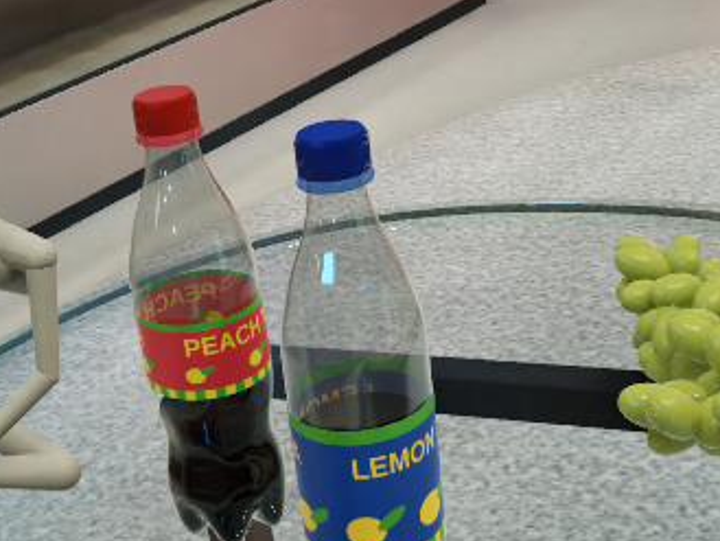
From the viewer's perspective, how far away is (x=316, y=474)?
0.54 metres

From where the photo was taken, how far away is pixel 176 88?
1.951 ft

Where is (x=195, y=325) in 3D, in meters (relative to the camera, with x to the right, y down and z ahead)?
(-0.076, 0.025, 0.600)

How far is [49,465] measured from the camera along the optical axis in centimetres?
71.2

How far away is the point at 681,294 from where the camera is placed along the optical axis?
76.4 centimetres

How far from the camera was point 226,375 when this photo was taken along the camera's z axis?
0.61 m

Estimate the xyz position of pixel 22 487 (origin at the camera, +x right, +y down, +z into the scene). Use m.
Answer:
(-0.187, 0.120, 0.715)

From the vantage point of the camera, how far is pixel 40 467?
711mm

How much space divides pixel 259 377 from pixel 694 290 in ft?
0.92

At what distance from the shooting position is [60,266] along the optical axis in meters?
2.09

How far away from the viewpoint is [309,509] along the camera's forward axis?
1.812 ft

